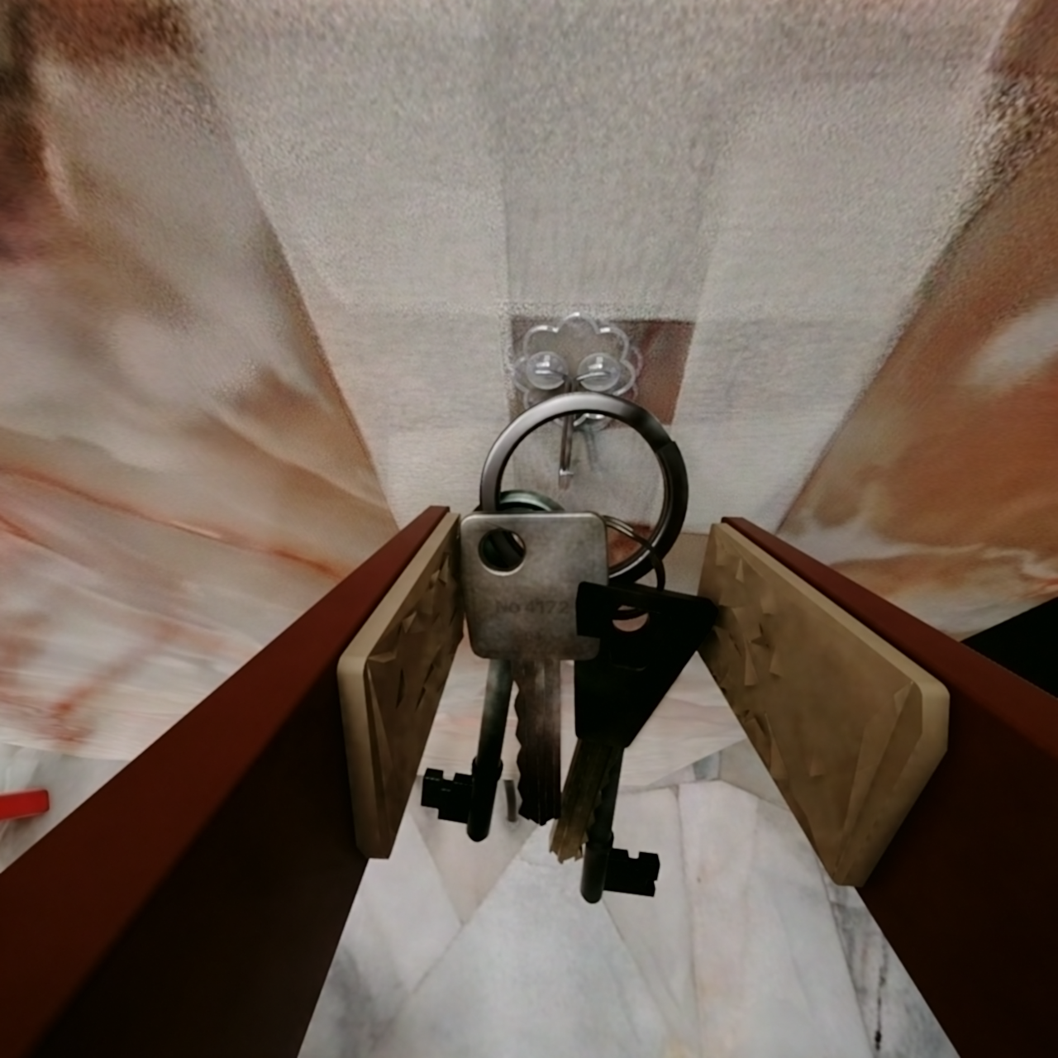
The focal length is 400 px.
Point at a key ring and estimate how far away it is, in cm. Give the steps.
Position in the image: (577, 611)
Opposite edges: (466, 618), (684, 667)
Apparent size = √((684 − 466)² + (667 − 618)²) = 223 px
Actual size ≈ 3.5 cm
Distance = focal length × actual size / apparent size = 400 × 3.5 / 223 = 6.3 cm
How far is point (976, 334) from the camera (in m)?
0.07
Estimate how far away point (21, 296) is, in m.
0.07
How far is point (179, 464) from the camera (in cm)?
10.3
